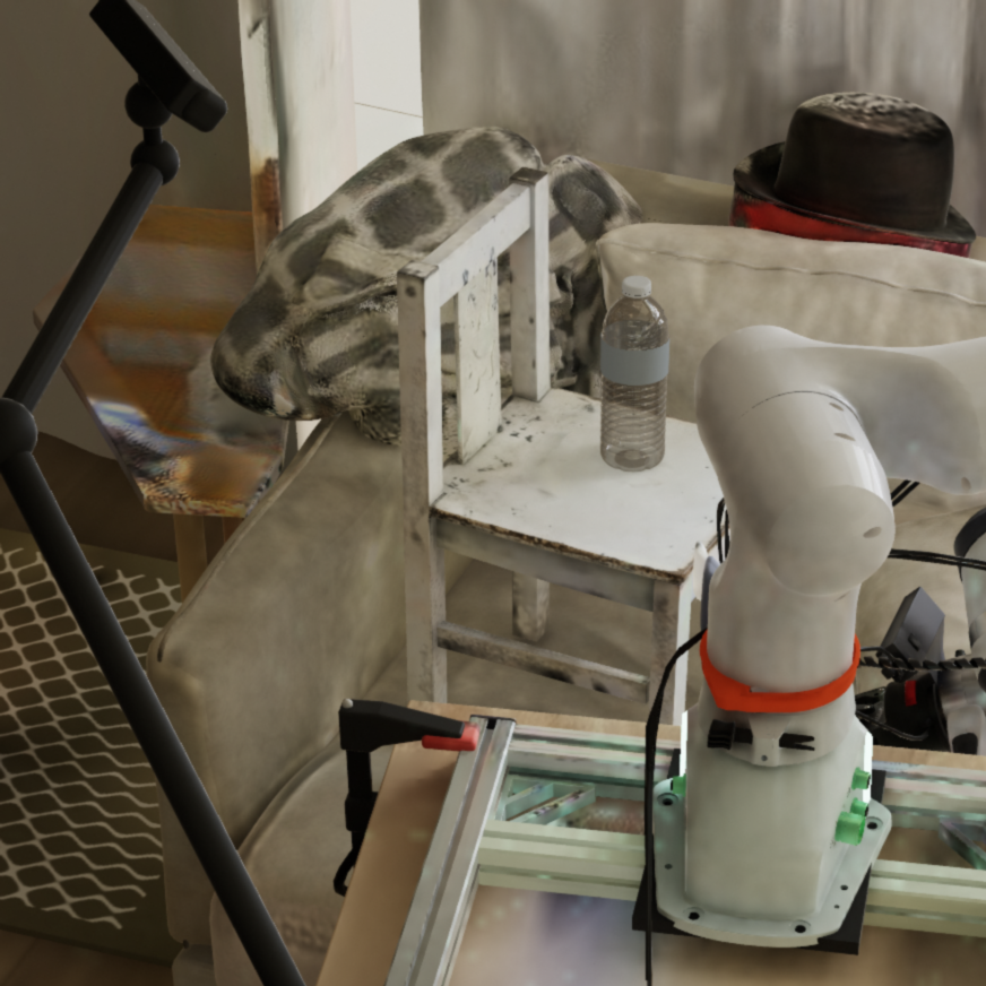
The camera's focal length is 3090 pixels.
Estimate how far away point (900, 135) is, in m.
3.24
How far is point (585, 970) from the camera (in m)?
2.33
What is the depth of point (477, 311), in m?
2.98
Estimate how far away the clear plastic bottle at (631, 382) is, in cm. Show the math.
Physical span ≈ 6.3 cm
Edges: (601, 382), (666, 382)
Span in pixels = 666 - 601 = 65 px
Depth = focal length · physical span / span in pixels = 3090 · 6.3 / 65 = 299.5 cm
